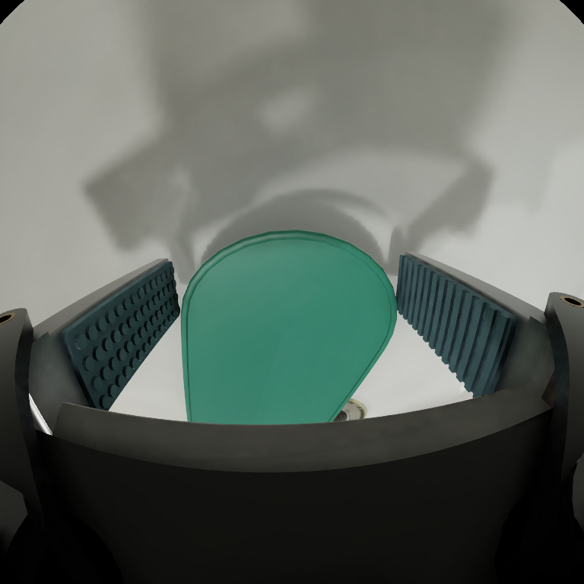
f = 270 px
Input: Is the green rounded plate seen at column 299, row 347 nearer than 4.7 centimeters to the camera or not?
Output: no
Input: How far away does point column 83, row 145 sit from the point where this was shot, in centimeters?
Output: 6.0
Input: Which is closer to where the photo was taken from, point column 456, row 346 or point column 409, row 228?
Output: point column 456, row 346
Input: what is distance between point column 409, row 228 and the green rounded plate seen at column 299, row 347
(in centimeters)
Output: 6.9
